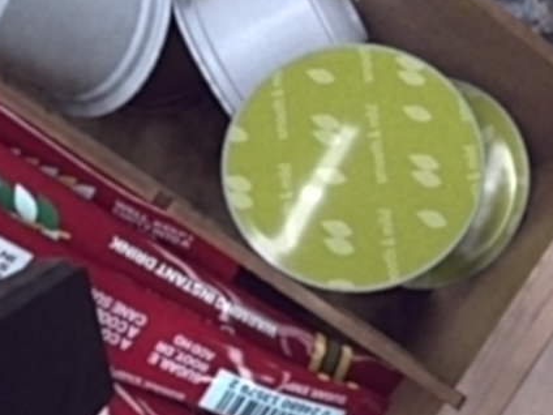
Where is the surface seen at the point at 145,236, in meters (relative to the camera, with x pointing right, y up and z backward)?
(-0.028, -0.008, -0.121)

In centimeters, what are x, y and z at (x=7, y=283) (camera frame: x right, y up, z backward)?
(-3.3, -1.1, -7.1)

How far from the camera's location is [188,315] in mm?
116

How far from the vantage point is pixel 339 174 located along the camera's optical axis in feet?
0.337

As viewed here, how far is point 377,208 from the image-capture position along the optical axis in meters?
0.099

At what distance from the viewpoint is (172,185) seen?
169mm

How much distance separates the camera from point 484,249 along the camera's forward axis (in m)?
0.120

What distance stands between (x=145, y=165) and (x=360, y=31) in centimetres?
7.9

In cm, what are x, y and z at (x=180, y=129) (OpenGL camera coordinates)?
(-2.7, 2.2, -17.2)

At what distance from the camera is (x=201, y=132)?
0.561 ft

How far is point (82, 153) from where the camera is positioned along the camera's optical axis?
10.4 cm

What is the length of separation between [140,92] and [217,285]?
0.071 metres

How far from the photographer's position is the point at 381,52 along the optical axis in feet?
0.366

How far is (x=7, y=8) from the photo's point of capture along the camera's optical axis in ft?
0.357
